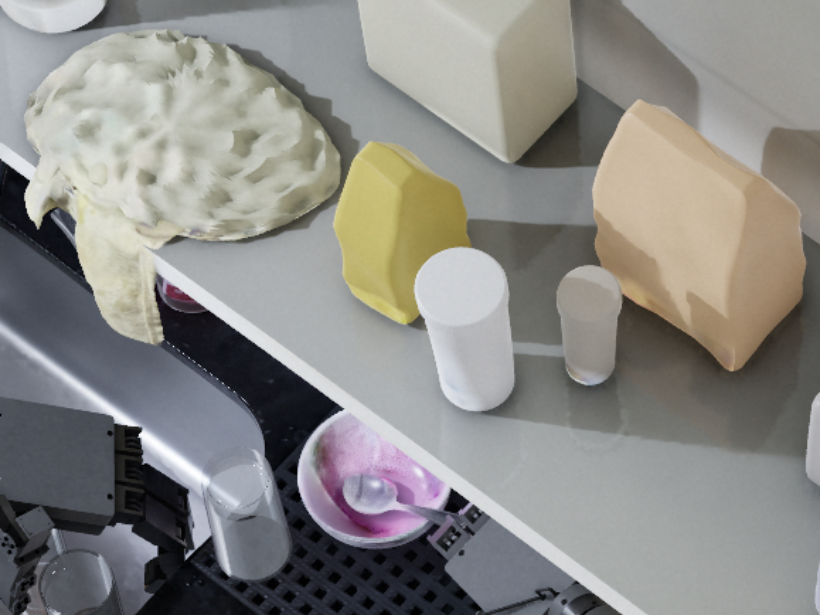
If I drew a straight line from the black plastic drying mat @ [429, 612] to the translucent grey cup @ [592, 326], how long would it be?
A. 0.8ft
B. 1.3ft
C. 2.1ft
C
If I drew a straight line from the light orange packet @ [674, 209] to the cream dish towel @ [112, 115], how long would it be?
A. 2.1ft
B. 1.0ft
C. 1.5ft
C
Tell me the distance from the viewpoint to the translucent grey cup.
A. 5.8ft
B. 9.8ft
B
